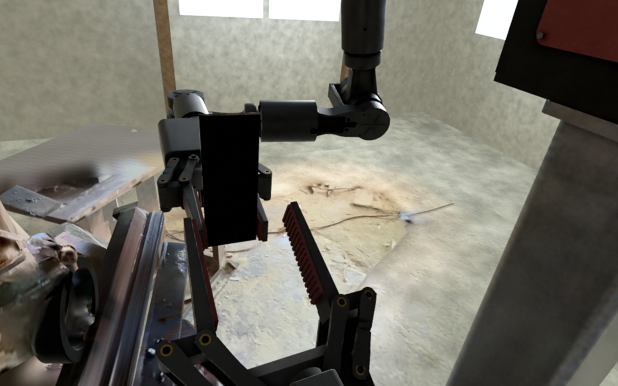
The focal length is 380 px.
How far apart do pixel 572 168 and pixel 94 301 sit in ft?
1.738

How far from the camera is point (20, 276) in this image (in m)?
0.316

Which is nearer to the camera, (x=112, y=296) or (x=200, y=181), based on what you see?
(x=200, y=181)

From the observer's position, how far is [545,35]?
0.402m

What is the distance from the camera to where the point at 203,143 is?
29.0 centimetres

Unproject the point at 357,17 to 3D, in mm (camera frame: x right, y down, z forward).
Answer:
(77, -277, 612)

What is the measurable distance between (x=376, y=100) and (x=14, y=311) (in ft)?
1.947

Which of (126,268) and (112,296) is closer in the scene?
(112,296)

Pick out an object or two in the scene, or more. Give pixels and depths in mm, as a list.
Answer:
- black rectangular block [225, 140]: 294 mm
- thick black ring [47, 334]: 323 mm

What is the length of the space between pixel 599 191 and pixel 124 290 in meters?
0.535

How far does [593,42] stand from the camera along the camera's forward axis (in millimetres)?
361

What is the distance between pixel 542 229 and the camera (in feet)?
1.472

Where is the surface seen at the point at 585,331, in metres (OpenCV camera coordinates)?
(0.306, 0.153, 0.419)

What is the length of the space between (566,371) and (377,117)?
45.5 cm

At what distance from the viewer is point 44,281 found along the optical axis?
32.7 cm

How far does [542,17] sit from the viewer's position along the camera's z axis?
1.319 feet

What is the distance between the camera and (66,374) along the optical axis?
0.352 meters

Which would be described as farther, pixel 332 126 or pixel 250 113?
pixel 332 126
